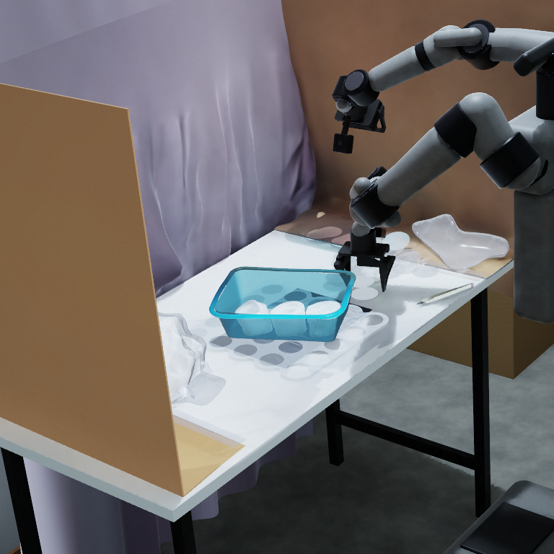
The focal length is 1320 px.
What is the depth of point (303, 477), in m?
3.648
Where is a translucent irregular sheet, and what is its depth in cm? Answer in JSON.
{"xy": [453, 249], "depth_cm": 309.2}
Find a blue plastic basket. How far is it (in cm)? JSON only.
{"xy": [308, 326], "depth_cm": 275.8}
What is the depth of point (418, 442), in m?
3.453
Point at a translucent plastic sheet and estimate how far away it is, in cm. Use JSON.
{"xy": [213, 340], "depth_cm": 283.6}
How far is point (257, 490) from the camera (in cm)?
361.0
